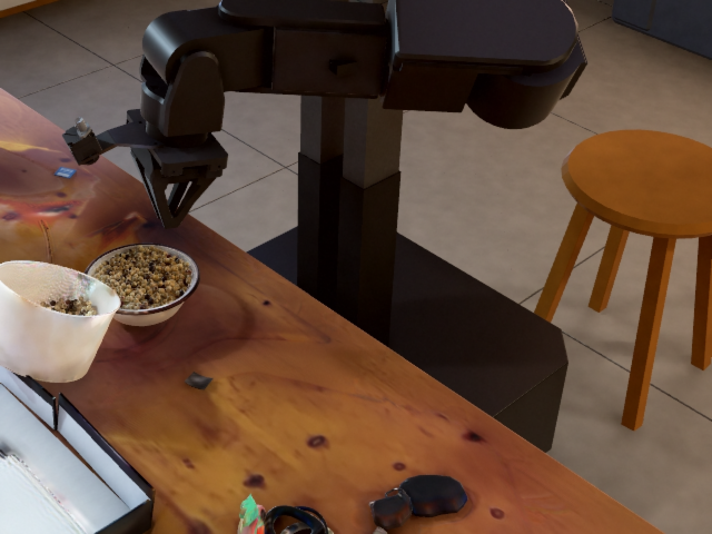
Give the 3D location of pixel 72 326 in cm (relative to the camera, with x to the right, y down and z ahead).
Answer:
(-25.7, 5.4, 101.4)

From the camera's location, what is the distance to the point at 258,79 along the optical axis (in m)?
1.022

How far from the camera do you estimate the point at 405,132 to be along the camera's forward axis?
2993 mm

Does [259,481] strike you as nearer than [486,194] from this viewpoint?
Yes

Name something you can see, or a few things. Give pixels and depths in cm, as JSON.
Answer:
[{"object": "white bowl", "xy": [157, 312], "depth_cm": 110.4}, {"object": "white cup", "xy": [42, 355], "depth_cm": 101.9}, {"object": "filled bowl", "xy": [130, 299], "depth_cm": 111.6}]

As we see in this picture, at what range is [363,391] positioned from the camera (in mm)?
1083

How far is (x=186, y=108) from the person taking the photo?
990mm

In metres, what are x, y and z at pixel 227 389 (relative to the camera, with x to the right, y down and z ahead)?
(-0.124, 0.119, 1.077)

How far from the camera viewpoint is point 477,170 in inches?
112.27

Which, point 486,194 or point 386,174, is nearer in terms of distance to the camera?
point 386,174

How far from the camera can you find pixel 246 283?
1.213m

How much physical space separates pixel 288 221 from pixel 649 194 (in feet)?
3.142

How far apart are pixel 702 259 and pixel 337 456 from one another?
4.272 feet

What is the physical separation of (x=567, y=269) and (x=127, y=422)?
1.248m

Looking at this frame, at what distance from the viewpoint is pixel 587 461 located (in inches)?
80.70

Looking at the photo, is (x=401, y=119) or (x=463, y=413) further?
(x=401, y=119)

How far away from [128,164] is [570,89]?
1921mm

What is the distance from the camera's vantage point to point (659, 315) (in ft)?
6.596
